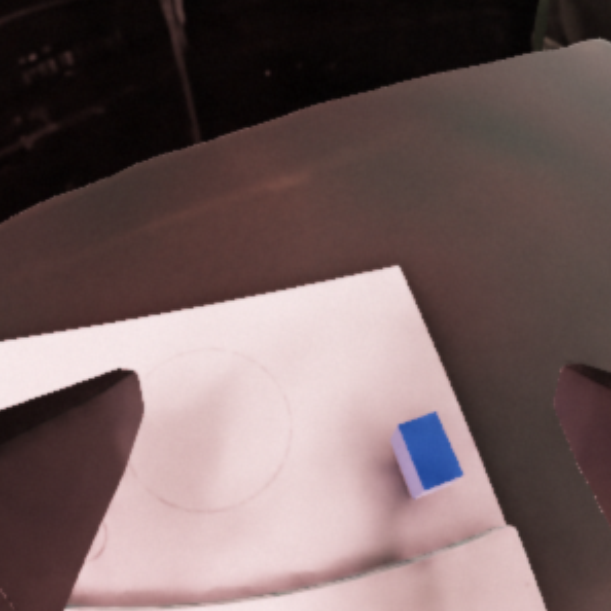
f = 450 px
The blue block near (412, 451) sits 0.118m from the camera.
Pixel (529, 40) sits 0.807m from the camera.
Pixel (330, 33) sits 0.688m from the camera.
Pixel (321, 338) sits 0.169m from the camera.
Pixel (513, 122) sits 0.251m from the camera.
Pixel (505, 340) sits 0.171m from the camera.
